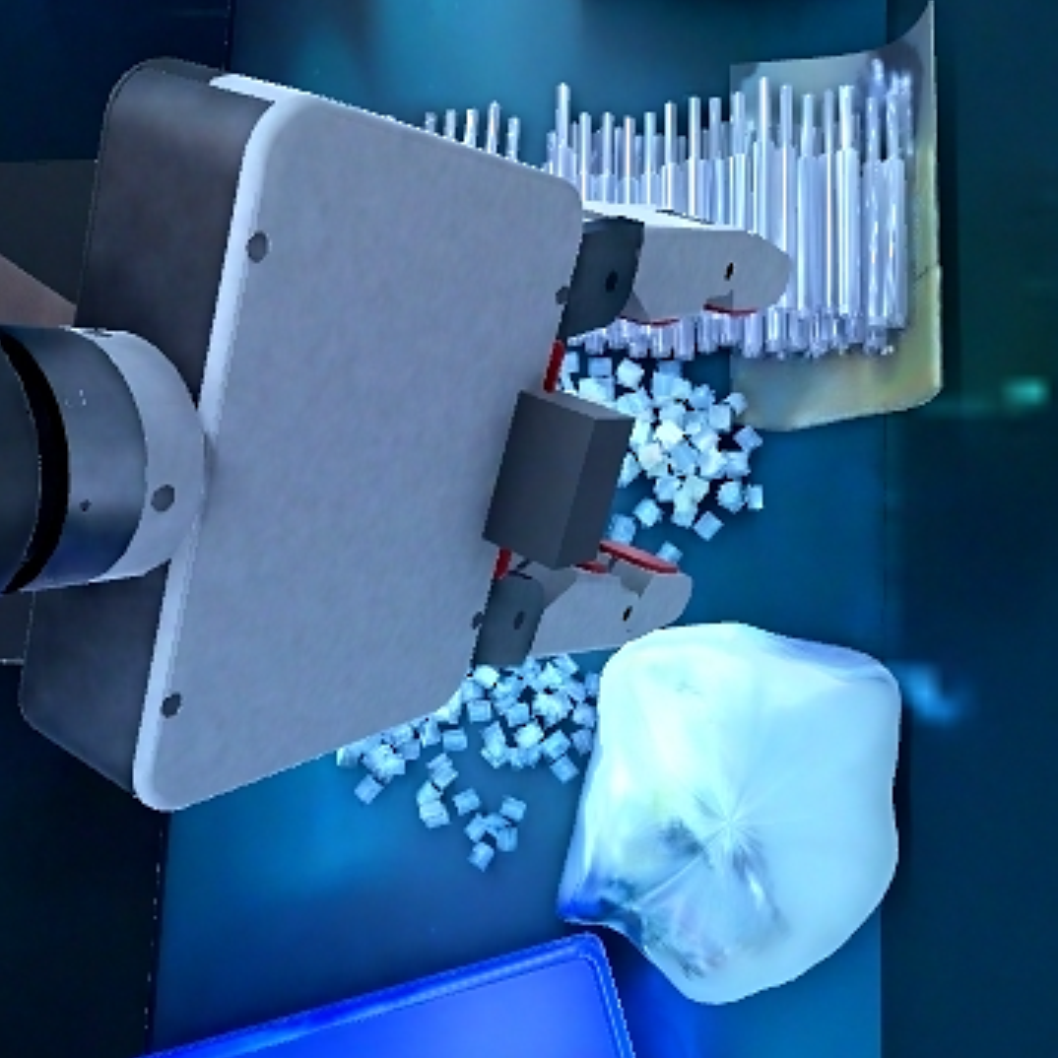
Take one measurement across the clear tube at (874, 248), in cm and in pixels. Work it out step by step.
True size ≈ 13.5 cm
Endpoints: (874, 97), (874, 330)
Size in pixels = 330 - 97 = 233 px
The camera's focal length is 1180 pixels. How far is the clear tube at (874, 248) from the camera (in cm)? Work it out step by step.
Depth = focal length * true size / size in pixels = 1180 * 13.5 / 233 = 68.4 cm
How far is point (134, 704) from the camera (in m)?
0.229
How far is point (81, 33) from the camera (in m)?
1.458
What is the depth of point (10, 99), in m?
1.455
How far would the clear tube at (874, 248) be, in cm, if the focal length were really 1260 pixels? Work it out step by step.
Depth = focal length * true size / size in pixels = 1260 * 13.5 / 233 = 73.0 cm
